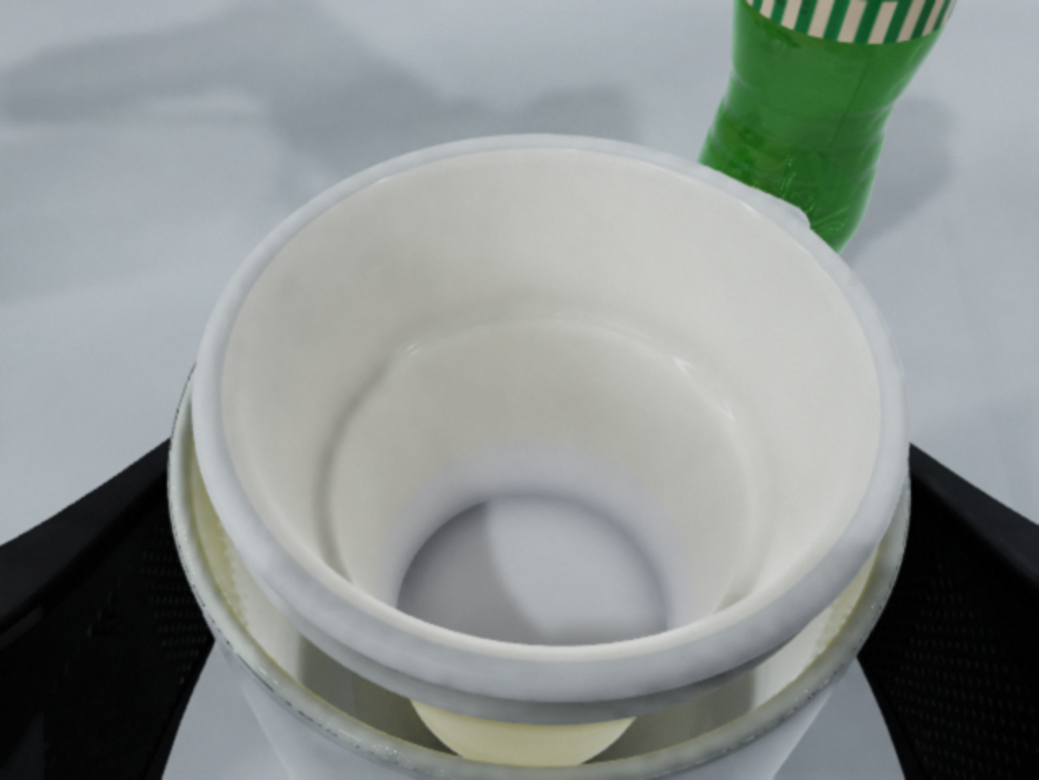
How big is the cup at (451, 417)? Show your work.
True size ≈ 7.0 cm
Edges: (191, 417), (910, 417)
Size in pixels = 910 - 191 = 719 px
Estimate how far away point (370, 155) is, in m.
0.336
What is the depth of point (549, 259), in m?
0.115
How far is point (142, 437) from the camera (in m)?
0.249
